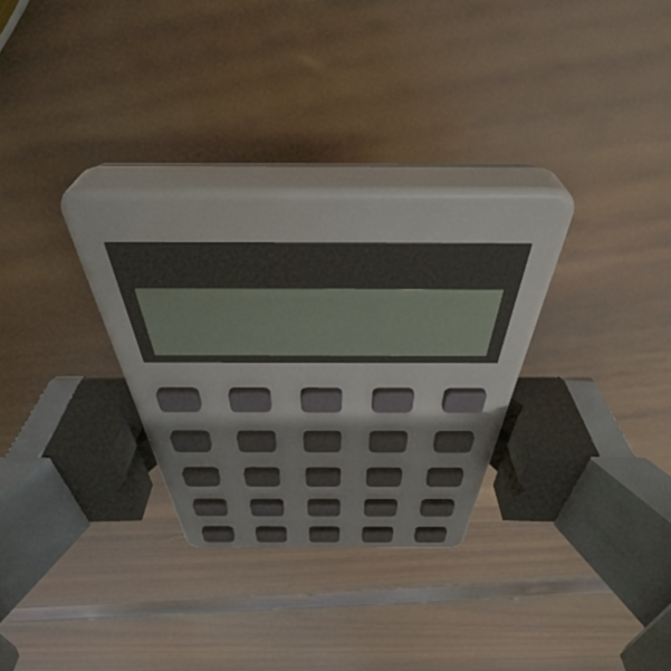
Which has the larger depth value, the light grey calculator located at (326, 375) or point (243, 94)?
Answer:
Point (243, 94).
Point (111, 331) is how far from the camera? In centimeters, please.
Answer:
6.8 centimeters.
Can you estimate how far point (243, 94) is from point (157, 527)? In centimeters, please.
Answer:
17.1 centimeters.
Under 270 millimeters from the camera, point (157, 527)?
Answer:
Yep.
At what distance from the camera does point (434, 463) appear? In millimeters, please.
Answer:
88 millimeters.
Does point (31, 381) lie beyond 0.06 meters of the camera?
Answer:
Yep.
